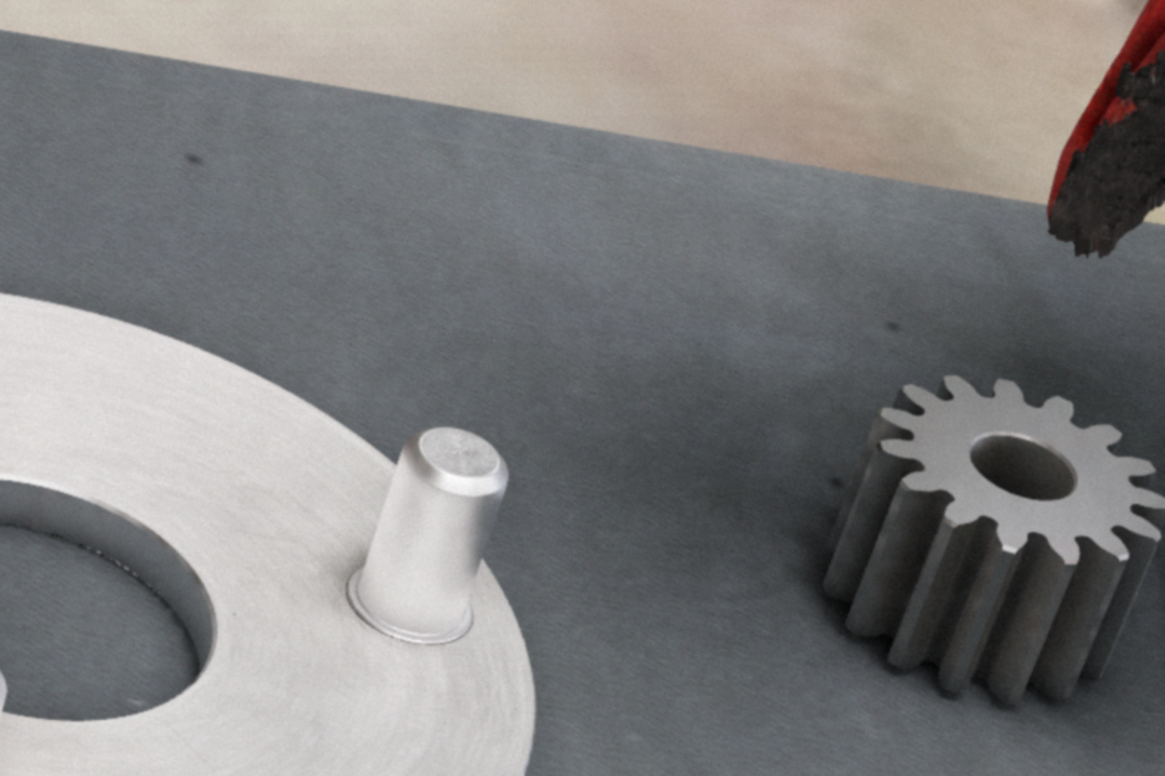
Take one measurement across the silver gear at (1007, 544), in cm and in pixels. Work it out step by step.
Real size ≈ 4.2 cm
Endpoints: (850, 484), (1136, 594)
Apparent size = √((1136 - 850)² + (594 - 484)²) = 306 px
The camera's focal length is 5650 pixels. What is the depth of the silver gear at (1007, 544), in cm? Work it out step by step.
Distance from the camera = focal length · real size / apparent size = 5650 · 4.2 / 306 = 77.5 cm
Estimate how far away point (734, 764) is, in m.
0.753
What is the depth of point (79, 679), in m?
0.733
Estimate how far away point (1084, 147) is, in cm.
78.7
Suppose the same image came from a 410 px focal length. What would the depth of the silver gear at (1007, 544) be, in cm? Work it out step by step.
Distance from the camera = focal length · real size / apparent size = 410 · 4.2 / 306 = 5.6 cm
